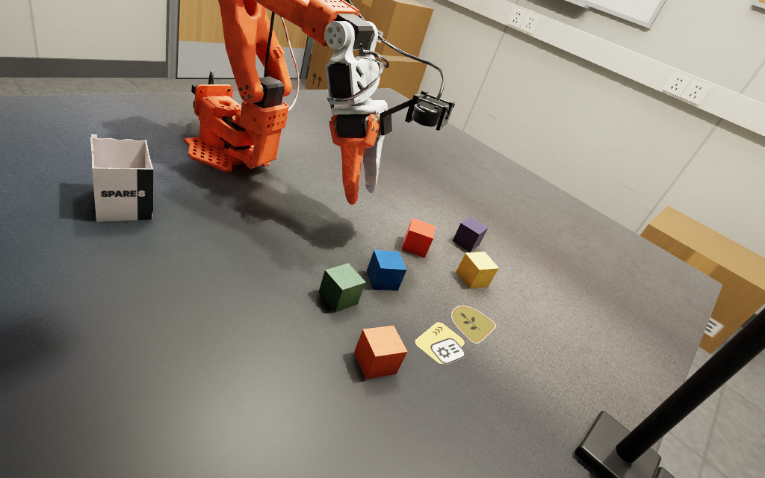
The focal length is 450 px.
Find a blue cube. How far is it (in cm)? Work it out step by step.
Position in the image: (391, 272)
Opposite edges: (385, 290), (388, 251)
Apparent size = √((388 - 385)² + (290 - 251)²) = 39 px
Actual size ≈ 4.1 cm
Depth = focal length · actual size / apparent size = 450 · 4.1 / 39 = 47.3 cm
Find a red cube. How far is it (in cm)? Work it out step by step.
Position in the image: (419, 230)
Opposite edges: (413, 253), (424, 222)
Apparent size = √((424 - 413)² + (253 - 222)²) = 33 px
Actual size ≈ 4.0 cm
Depth = focal length · actual size / apparent size = 450 · 4.0 / 33 = 54.5 cm
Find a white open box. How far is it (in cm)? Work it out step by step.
Position in the image: (120, 183)
Opposite edges: (121, 139), (124, 220)
Apparent size = √((124 - 121)² + (220 - 139)²) = 81 px
Actual size ≈ 8.1 cm
Depth = focal length · actual size / apparent size = 450 · 8.1 / 81 = 45.0 cm
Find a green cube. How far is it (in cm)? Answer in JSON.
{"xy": [344, 294], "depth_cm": 40.8}
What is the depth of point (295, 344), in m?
0.38
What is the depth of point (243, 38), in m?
0.48
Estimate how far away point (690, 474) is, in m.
1.35
